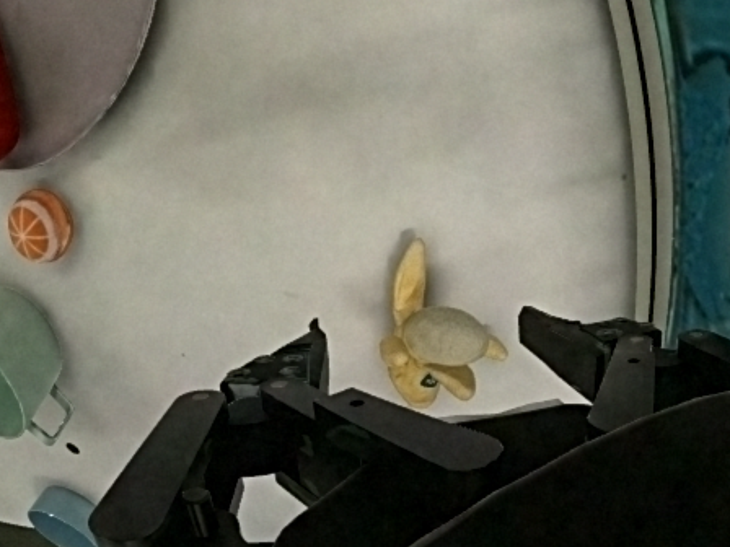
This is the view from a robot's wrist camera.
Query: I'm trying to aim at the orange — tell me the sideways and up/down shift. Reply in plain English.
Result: Needs 26.0 centimeters left and 4.3 centimeters up to point at the orange.
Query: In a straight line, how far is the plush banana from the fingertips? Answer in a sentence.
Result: The fingertips are 10.1 centimeters from the plush banana.
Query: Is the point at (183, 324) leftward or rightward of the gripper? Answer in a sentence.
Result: I'm going with left.
